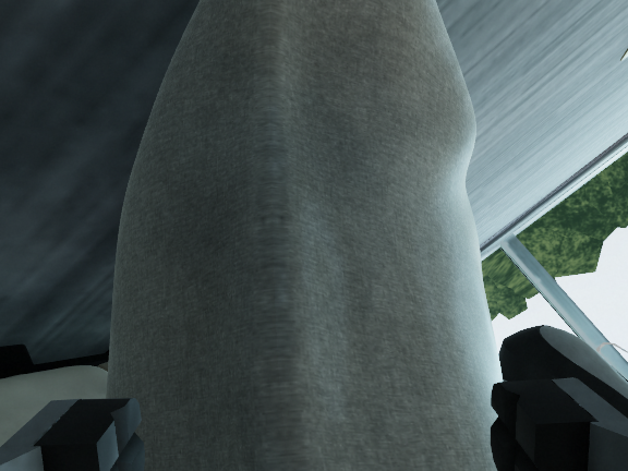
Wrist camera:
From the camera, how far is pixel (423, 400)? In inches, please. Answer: Roughly 5.0 inches.
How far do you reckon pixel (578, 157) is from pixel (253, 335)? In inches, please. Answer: Roughly 64.2 inches.
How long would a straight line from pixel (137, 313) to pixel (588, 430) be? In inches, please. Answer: Just about 5.3 inches.
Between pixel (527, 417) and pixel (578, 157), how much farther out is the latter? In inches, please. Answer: Pixel (578, 157) is 55.4 inches farther back.
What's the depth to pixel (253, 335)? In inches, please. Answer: 4.5 inches or so.
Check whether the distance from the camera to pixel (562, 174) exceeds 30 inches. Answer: yes
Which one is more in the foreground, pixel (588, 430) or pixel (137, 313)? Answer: Pretty sure it's pixel (588, 430).
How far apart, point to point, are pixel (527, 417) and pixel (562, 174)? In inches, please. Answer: My estimate is 68.2 inches.
